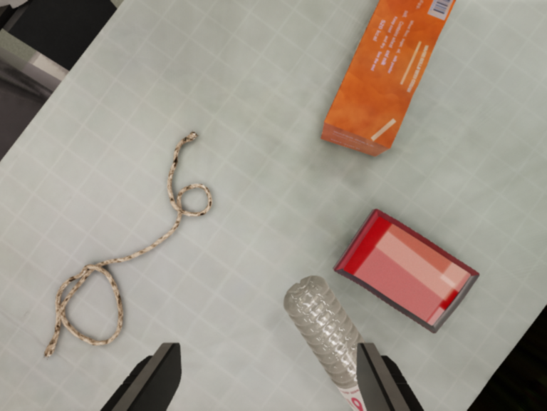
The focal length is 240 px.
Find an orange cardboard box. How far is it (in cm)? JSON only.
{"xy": [372, 123], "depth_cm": 27.6}
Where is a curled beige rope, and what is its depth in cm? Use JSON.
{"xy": [98, 267], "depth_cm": 31.4}
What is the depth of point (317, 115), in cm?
32.5
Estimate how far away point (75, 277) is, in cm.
31.9
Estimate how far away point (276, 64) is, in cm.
32.6
